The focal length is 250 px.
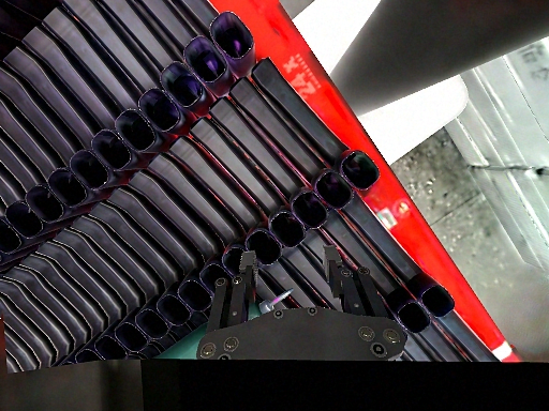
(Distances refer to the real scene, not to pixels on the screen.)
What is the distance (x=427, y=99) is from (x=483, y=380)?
2.764ft

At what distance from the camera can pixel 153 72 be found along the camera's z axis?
22.5 centimetres

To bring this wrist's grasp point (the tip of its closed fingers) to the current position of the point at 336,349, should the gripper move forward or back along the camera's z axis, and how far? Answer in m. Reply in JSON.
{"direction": "back", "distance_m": 0.073}

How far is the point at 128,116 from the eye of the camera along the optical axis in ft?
0.670

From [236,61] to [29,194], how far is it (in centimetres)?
20.5

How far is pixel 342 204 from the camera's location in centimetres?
21.3

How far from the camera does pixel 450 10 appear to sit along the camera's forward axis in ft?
0.625

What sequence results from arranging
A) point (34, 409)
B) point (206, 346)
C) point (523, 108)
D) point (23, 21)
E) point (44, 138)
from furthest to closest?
point (523, 108) → point (44, 138) → point (23, 21) → point (206, 346) → point (34, 409)

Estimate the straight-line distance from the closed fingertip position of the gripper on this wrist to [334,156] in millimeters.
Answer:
103

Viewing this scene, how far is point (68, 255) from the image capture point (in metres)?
0.259

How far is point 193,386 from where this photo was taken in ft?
0.056

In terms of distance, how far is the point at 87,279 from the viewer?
264 mm

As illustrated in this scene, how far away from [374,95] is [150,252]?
1.267 feet

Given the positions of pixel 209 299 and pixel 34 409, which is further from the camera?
pixel 209 299

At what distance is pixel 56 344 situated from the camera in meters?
0.278

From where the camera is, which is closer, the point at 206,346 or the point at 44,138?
the point at 206,346

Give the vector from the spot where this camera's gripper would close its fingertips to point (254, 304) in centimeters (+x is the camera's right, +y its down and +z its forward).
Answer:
(-2.9, 5.6, 5.7)

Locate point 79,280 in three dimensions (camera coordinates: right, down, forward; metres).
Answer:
(-0.204, 0.079, 0.265)

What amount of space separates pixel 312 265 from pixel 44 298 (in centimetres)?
28.6

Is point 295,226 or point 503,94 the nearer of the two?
point 295,226

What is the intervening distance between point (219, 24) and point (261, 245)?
0.189 meters

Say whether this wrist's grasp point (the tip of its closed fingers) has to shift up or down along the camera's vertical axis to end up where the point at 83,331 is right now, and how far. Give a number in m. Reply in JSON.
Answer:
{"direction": "down", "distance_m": 0.101}

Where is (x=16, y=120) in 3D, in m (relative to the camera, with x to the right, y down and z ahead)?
(-0.236, -0.078, 0.232)

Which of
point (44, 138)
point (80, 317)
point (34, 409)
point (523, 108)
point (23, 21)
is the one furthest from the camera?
point (523, 108)

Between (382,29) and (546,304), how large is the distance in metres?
1.503

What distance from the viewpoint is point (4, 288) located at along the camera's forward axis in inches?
10.48

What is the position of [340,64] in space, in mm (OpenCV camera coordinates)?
(121, -258, 462)
